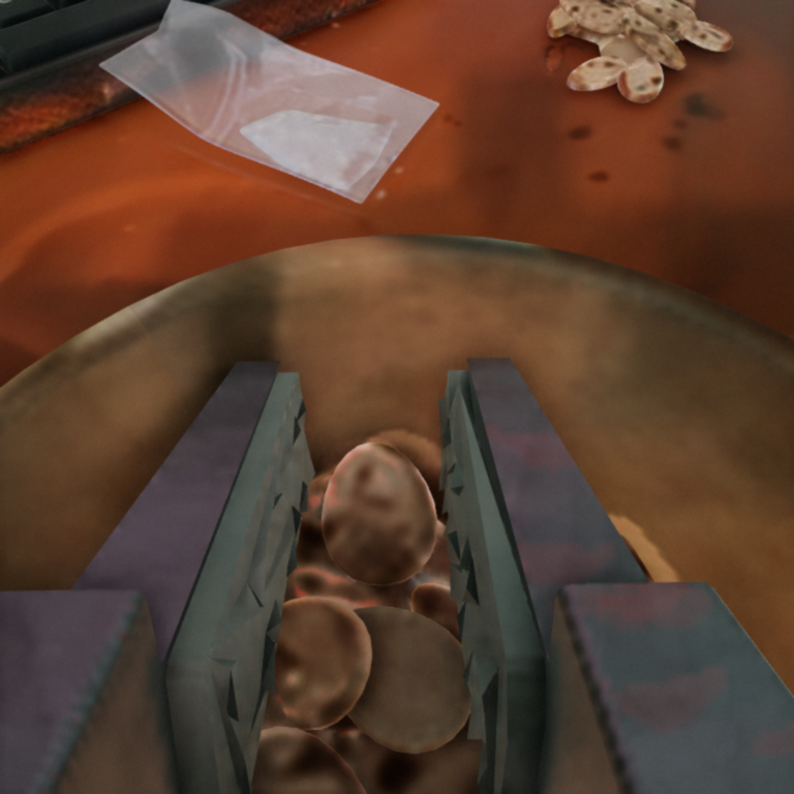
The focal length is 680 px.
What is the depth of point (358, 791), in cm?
6.3
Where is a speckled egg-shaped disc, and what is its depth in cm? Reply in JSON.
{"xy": [357, 508], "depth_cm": 8.1}
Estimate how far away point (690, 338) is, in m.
0.07
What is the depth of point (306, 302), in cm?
7.7
